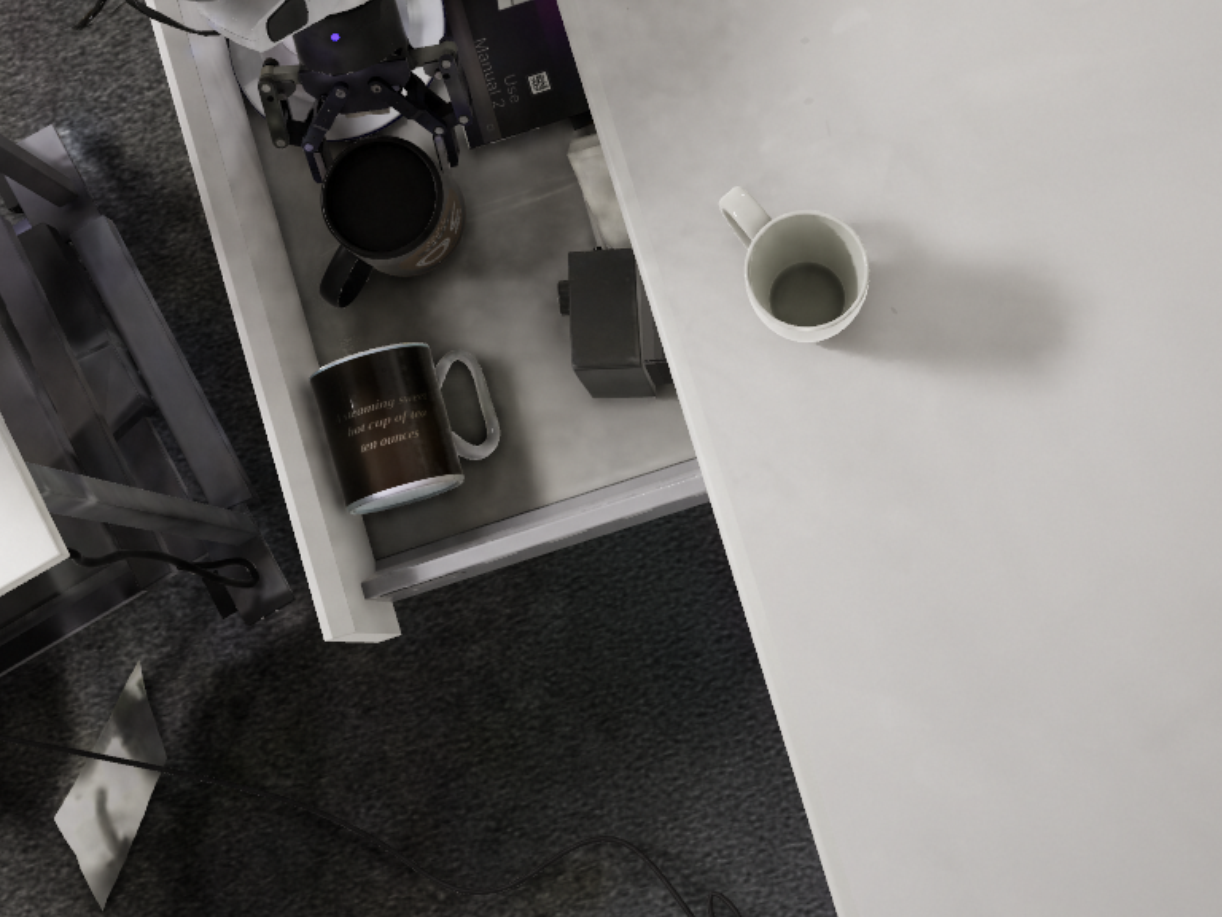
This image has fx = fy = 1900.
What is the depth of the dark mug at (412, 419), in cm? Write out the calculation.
True span ≈ 12.3 cm
Endpoints: (328, 444), (489, 397)
Span in pixels = √((489 − 328)² + (444 − 397)²) = 168 px
Distance from the camera = focal length × true span / span in pixels = 1900 × 12.3 / 168 = 139.1 cm
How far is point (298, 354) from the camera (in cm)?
134.9
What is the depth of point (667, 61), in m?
1.20
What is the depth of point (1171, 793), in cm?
110.6
